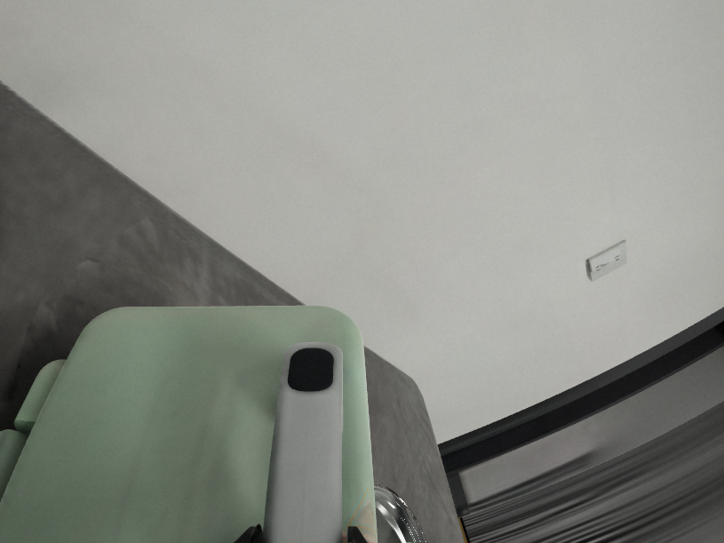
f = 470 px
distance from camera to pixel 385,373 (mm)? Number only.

936

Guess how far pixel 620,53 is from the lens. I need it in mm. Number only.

495

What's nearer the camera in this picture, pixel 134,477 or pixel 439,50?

pixel 134,477

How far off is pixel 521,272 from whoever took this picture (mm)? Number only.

839

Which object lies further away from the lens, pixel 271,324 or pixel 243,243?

pixel 243,243

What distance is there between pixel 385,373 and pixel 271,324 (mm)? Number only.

722

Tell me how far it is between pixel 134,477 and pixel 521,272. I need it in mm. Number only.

785

